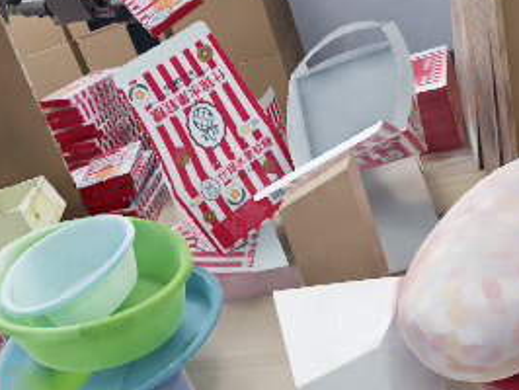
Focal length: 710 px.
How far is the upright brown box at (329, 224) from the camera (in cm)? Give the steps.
True size ~ 12.1 cm
Endpoints: (287, 237), (371, 212)
Size in the image = sqrt((371 - 287)**2 + (237 - 212)**2) = 88 px
Depth = focal length * true size / size in the image = 710 * 12.1 / 88 = 97.6 cm
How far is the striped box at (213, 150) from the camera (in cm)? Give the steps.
True size ~ 35.8 cm
Endpoints: (152, 48), (259, 227)
Size in the image = sqrt((259 - 152)**2 + (227 - 48)**2) = 209 px
Depth = focal length * true size / size in the image = 710 * 35.8 / 209 = 121.6 cm
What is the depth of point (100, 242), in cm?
104.0
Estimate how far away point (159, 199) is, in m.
1.70
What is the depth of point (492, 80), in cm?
107.1
